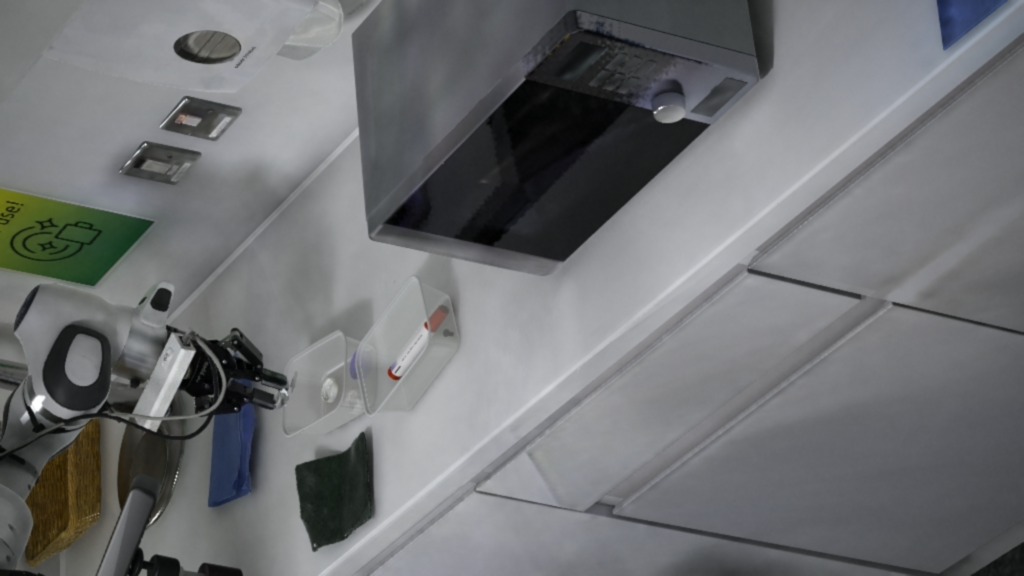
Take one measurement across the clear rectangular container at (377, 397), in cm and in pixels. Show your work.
Actual size ≈ 18.1 cm
Edge pixels: (363, 406), (446, 295)
Size in pixels = √((446 - 363)² + (406 - 295)²) = 139 px
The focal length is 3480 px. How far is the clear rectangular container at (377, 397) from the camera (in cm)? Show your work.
Depth = focal length × actual size / size in pixels = 3480 × 18.1 / 139 = 453.2 cm
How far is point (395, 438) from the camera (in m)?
4.361
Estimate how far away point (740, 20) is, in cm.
377.8
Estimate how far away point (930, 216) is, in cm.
377.2
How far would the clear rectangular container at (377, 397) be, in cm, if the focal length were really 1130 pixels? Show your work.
Depth = focal length × actual size / size in pixels = 1130 × 18.1 / 139 = 147.1 cm
